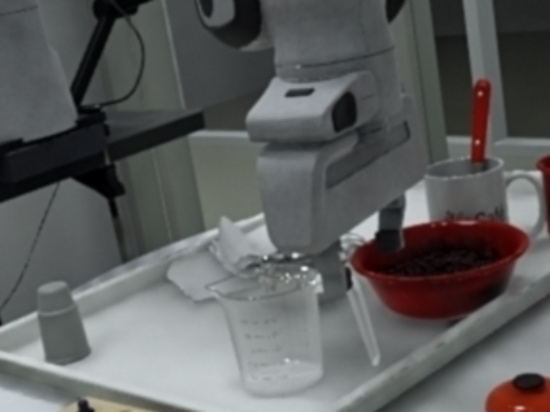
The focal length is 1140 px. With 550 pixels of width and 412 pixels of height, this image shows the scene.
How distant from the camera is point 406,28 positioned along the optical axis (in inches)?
101.14

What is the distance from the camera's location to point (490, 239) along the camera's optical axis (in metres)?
1.086

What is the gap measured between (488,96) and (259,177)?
47.0cm

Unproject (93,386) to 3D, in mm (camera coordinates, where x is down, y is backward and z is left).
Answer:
(155, -967, 155)

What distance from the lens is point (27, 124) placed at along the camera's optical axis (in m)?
1.267

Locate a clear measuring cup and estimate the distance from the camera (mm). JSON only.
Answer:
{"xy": [267, 350], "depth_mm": 905}

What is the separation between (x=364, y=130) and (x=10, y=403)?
1.410 feet

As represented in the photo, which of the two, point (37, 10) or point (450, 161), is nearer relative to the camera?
point (450, 161)

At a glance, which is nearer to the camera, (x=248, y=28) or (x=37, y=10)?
(x=248, y=28)

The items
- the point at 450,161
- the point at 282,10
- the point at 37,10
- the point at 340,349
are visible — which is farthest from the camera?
the point at 37,10

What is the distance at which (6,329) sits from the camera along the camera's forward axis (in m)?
1.120

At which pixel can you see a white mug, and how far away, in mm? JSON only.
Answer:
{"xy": [481, 192], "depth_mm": 1116}

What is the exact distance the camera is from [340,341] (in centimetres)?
100.8

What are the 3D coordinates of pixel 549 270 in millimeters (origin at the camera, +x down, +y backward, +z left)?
(58, -1025, -247)

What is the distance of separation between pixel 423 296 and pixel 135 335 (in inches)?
11.71

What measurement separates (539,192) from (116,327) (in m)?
0.448

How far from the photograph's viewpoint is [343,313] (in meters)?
1.074

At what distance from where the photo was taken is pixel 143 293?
1.233 m

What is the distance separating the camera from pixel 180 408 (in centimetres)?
86.9
